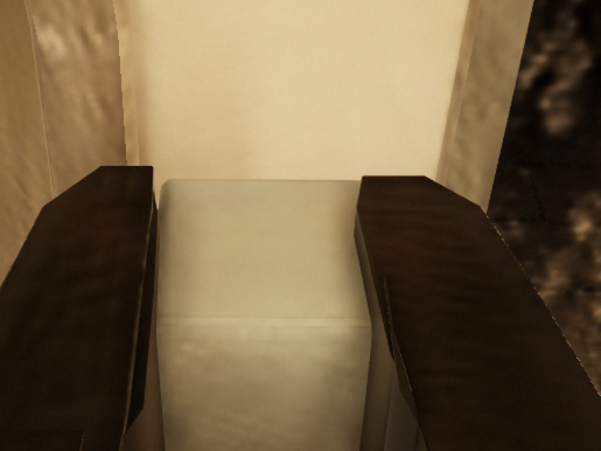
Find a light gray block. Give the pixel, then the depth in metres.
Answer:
(225, 318), 0.097 metres

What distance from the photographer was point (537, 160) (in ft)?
0.532

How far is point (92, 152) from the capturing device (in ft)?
0.518

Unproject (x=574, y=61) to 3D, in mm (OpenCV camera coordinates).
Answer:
(40, -24, 150)

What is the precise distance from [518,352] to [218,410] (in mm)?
32

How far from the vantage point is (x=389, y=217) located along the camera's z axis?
0.337ft

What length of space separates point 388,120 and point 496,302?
0.237ft

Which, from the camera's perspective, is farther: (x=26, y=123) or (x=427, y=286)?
(x=26, y=123)

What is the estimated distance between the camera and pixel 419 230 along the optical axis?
10.1 cm

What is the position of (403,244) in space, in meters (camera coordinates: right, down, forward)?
(0.010, 0.002, 0.099)

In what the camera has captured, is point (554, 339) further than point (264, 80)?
No

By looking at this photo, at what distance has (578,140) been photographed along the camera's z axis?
160 mm

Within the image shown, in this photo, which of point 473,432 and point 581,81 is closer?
point 473,432

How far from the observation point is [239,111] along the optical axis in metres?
0.160

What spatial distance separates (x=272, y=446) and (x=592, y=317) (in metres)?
0.097

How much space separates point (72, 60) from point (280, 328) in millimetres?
68

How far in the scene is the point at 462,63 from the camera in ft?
0.500

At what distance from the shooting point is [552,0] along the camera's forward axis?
14.3 cm
